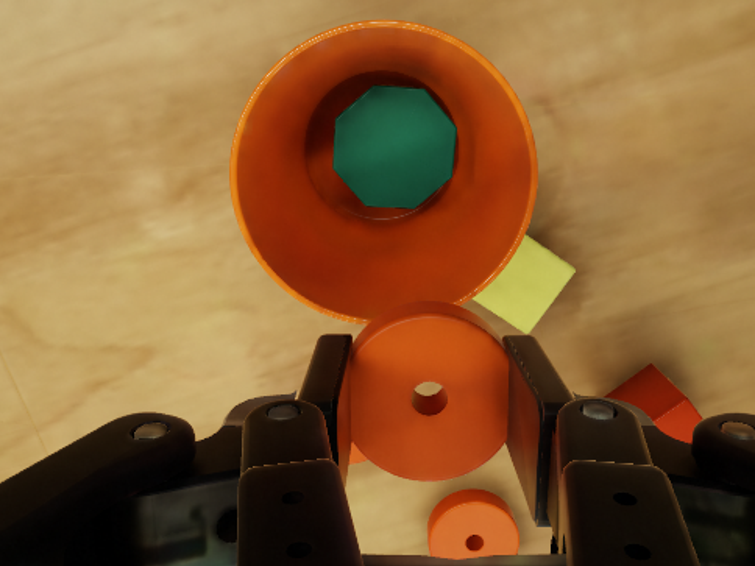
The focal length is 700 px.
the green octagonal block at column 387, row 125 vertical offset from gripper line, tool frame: up: 5.1 centimeters
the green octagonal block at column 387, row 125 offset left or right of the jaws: left: 0.9 centimeters
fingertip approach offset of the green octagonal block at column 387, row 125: 7.2 centimeters
